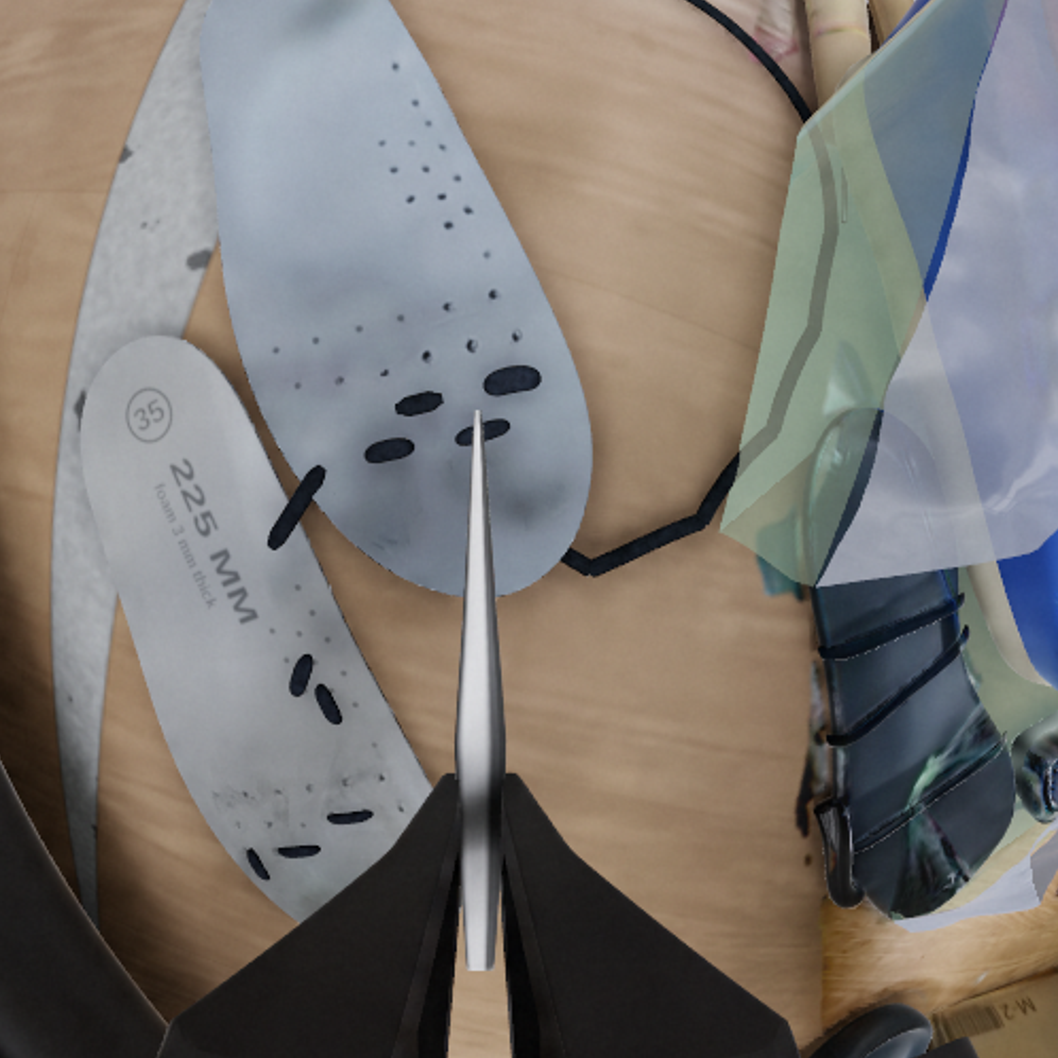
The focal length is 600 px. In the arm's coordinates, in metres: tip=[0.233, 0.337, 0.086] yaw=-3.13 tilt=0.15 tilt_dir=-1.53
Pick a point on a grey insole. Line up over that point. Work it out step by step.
Grey insole: pixel (315, 179)
Going straight down, the gripper lands at: (482, 667)
Offset right in the image ≈ -0.044 m
Offset up in the image ≈ 0.143 m
Image right, in the arm's axes = (cos(yaw), sin(yaw)) = (cos(-3.13), sin(-3.13)) = (-1.000, -0.012)
Image up, in the arm's axes = (-sin(yaw), cos(yaw)) = (0.012, -1.000)
Move = offset right × image right + offset up × image up = -0.044 × (-1.000, -0.012) + 0.143 × (0.012, -1.000) = (0.046, -0.142) m
Target = tip + move = (0.233, 0.337) + (0.046, -0.142) = (0.279, 0.195) m
Length of the move = √(0.046² + (-0.142)²) = 0.149 m
Lined up before moving (within 0.02 m)? 0.149 ≥ 0.02, so no
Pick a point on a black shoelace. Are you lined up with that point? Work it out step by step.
Black shoelace: pixel (693, 521)
Going straight down, the gripper lands at: (482, 667)
Offset right in the image ≈ 0.059 m
Offset up in the image ≈ 0.044 m
Image right, in the arm's axes = (cos(yaw), sin(yaw)) = (cos(-3.13), sin(-3.13)) = (-1.000, -0.012)
Image up, in the arm's axes = (-sin(yaw), cos(yaw)) = (0.012, -1.000)
Move = offset right × image right + offset up × image up = 0.059 × (-1.000, -0.012) + 0.044 × (0.012, -1.000) = (-0.058, -0.045) m
Target = tip + move = (0.233, 0.337) + (-0.058, -0.045) = (0.175, 0.292) m
Length of the move = √((-0.058)² + (-0.045)²) = 0.073 m
Lined up (within 0.02 m)? 0.073 ≥ 0.02, so no
